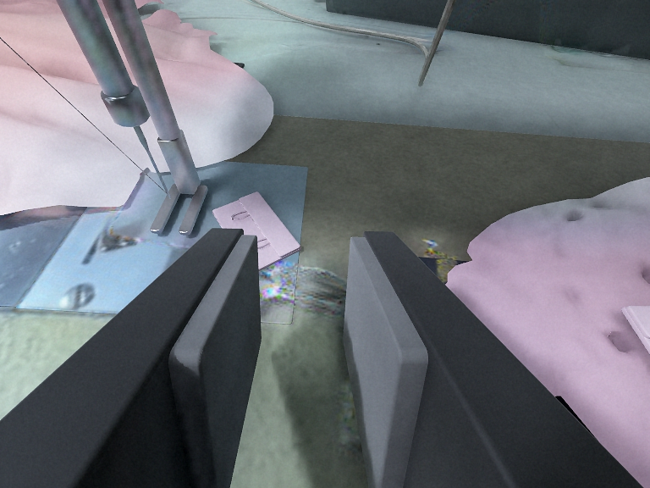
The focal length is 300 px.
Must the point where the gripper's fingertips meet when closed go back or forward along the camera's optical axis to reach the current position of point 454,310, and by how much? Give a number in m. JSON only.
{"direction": "back", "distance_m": 0.031}

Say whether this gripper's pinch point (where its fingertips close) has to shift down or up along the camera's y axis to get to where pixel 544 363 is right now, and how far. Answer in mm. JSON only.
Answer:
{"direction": "down", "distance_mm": 21}

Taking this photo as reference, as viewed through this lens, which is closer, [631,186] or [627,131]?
[631,186]

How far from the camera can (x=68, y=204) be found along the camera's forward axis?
0.351 feet

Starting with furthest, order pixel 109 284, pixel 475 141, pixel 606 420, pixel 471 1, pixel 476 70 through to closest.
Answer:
pixel 471 1, pixel 476 70, pixel 475 141, pixel 109 284, pixel 606 420

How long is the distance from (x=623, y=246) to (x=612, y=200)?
0.034 m

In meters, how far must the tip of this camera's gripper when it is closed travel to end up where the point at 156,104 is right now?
0.074

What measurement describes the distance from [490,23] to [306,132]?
227 millimetres

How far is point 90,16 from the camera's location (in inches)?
2.43

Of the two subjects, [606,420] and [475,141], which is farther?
[475,141]

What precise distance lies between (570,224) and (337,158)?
97mm

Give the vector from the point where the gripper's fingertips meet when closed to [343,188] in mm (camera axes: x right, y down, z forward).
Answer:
(13, -35, 63)

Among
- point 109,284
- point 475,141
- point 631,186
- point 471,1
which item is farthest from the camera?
point 471,1

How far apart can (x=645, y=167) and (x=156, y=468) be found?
229mm

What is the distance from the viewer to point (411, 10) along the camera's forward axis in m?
0.265

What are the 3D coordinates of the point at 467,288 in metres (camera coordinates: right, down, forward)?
(0.045, 0.014, 0.095)

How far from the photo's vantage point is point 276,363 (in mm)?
84

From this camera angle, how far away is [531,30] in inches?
10.10

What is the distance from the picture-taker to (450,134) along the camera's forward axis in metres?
0.163

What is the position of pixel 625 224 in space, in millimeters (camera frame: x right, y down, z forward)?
(109, -7, 109)

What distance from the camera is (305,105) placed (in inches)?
6.87

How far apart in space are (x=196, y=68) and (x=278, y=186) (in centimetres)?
10.6

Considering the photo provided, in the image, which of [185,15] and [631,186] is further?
[185,15]

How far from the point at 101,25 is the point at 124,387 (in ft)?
0.254

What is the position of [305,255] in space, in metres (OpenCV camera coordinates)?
(-0.007, 0.004, 0.108)

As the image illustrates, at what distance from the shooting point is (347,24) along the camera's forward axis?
265 millimetres

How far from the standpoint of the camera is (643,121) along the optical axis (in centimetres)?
18.8
